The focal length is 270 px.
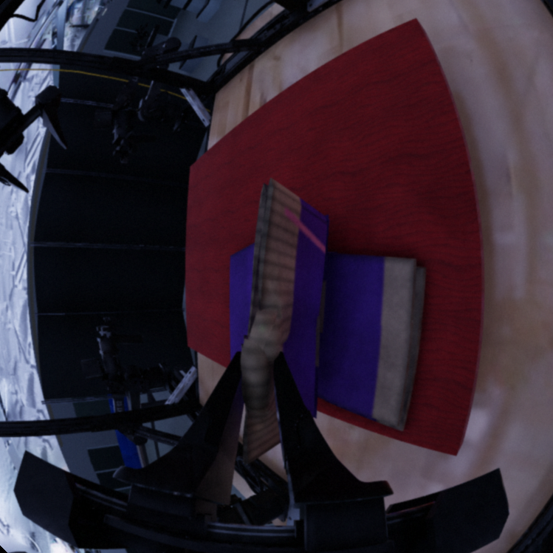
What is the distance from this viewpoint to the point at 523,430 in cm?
13.7

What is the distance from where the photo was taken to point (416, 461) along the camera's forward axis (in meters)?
0.216

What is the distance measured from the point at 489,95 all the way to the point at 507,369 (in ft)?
0.837

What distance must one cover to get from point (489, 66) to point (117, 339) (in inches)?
39.46

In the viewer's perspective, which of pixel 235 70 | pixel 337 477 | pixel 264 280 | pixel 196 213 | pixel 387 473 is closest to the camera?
pixel 337 477

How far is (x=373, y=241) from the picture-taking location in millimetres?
194

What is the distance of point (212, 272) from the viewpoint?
0.401 meters

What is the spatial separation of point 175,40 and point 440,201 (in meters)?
0.968

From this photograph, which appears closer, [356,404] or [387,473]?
[356,404]

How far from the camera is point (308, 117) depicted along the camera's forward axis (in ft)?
0.801

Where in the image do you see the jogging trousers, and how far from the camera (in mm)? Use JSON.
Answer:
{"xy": [283, 306], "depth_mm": 138}

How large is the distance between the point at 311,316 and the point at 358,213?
0.091 metres

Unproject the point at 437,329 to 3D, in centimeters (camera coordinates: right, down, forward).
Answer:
(10.7, 3.6, 15.4)

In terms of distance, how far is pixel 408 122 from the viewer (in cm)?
16.3

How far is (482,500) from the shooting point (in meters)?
0.043

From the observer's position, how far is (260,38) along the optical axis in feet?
1.319

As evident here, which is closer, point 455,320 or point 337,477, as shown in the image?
point 337,477

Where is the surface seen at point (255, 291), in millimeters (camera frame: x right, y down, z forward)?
(-11, 7, 135)
